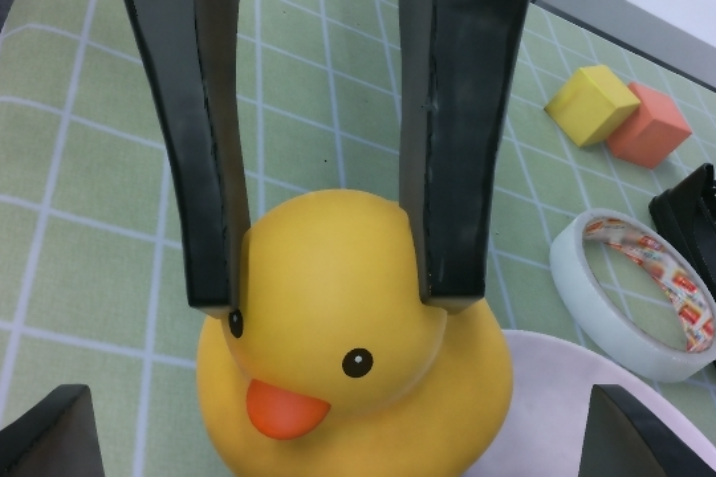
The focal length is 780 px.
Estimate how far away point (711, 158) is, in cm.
57.0
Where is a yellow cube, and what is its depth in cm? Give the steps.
Position in the image: (606, 97)
Edges: (563, 132), (617, 78)
Apparent span = √((617 - 563)² + (132 - 78)²) = 76 px
Actual span ≈ 4.7 cm
Depth = focal length · actual span / apparent span = 780 · 4.7 / 76 = 48.2 cm
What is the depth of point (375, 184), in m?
0.355
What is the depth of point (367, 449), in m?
0.098
